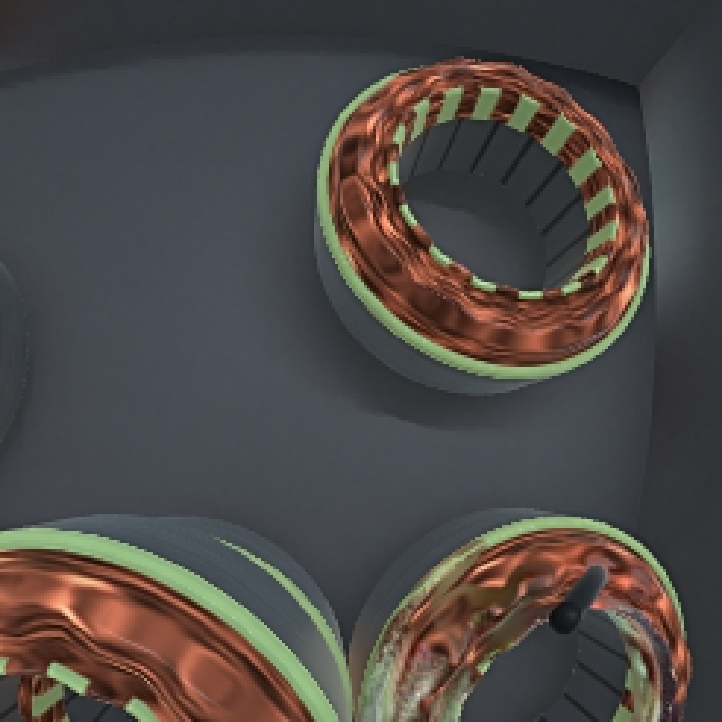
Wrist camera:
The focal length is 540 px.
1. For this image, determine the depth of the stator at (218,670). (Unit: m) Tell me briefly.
0.068 meters.
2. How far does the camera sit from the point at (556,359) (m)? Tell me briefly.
I'd estimate 0.157 meters.
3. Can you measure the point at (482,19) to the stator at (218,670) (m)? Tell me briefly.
The distance is about 0.262 meters.
